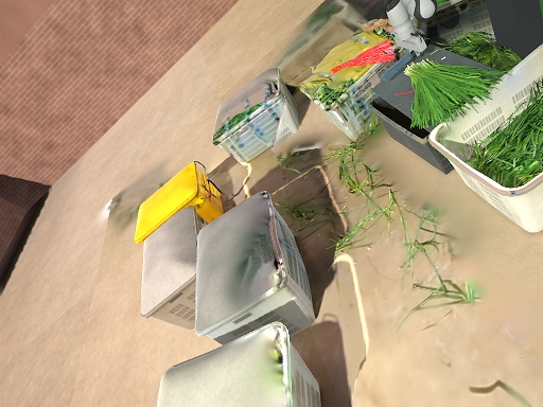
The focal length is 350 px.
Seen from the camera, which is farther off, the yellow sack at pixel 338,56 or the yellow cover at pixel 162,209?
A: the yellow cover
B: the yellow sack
A
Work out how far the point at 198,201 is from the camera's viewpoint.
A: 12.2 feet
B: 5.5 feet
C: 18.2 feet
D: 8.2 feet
D
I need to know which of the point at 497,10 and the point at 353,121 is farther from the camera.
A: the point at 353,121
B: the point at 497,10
A
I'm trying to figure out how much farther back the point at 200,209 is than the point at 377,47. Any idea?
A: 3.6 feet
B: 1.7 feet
B
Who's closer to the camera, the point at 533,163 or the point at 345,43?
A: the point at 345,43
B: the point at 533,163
B
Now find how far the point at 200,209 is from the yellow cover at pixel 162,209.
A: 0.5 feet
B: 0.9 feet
B
